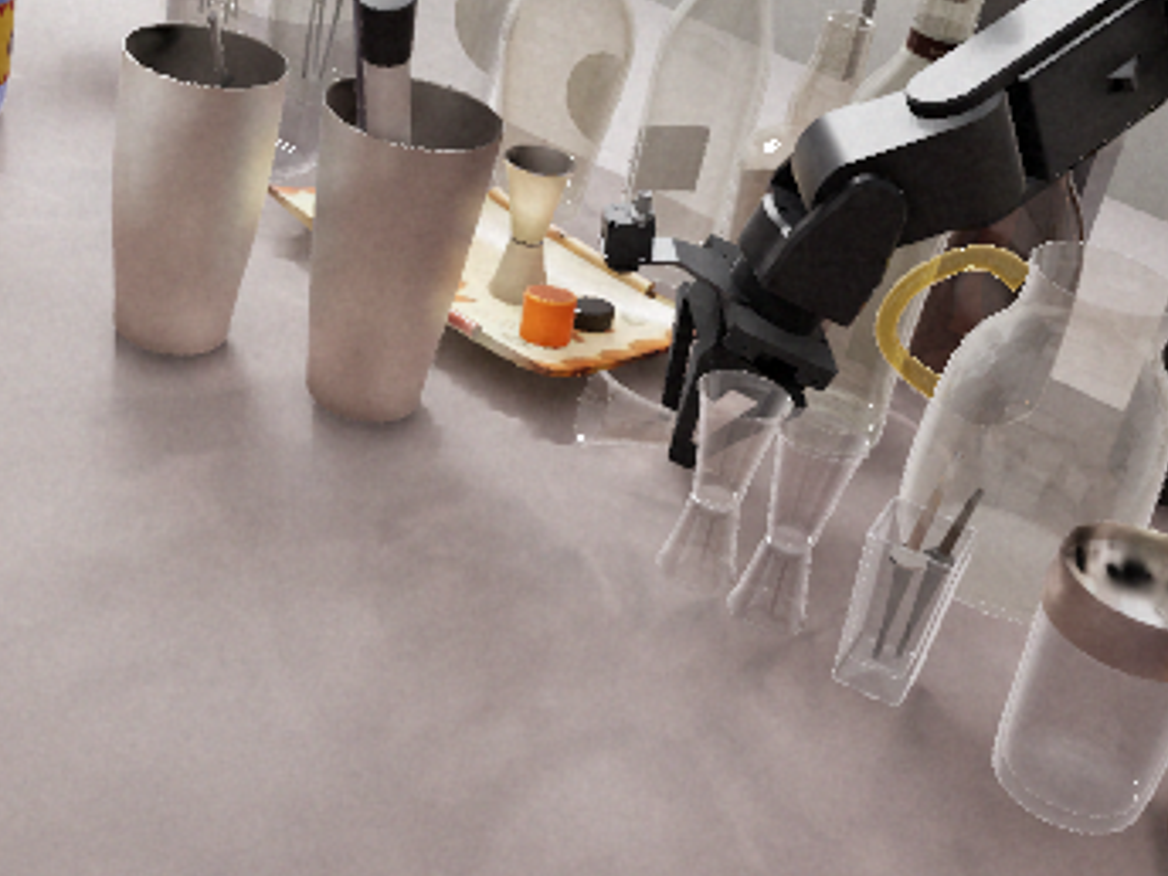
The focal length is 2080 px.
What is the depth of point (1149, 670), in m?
0.901
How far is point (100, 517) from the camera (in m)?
0.990
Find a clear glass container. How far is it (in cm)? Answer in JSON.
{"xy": [1111, 745], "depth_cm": 92.5}
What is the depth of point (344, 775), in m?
0.874
